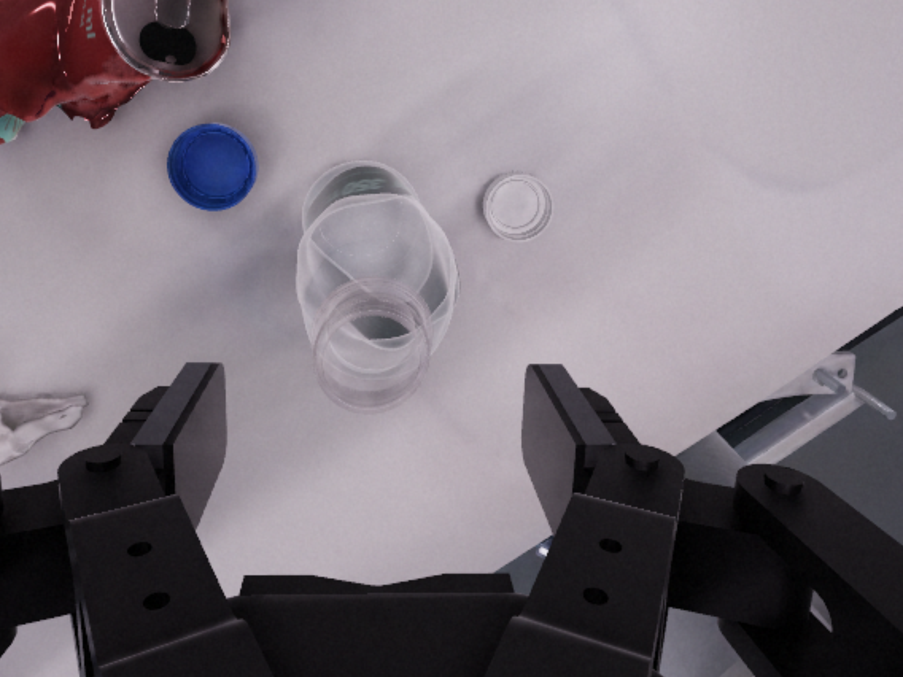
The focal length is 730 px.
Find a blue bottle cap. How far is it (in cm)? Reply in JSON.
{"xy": [194, 158], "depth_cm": 34.1}
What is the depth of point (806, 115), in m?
0.35
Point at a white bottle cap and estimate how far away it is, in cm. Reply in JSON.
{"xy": [527, 212], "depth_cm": 35.4}
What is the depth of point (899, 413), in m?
1.23
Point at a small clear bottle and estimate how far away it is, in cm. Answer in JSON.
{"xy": [372, 224], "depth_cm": 21.6}
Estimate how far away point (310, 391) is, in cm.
37.2
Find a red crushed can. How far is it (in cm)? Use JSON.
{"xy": [2, 67], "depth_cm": 29.0}
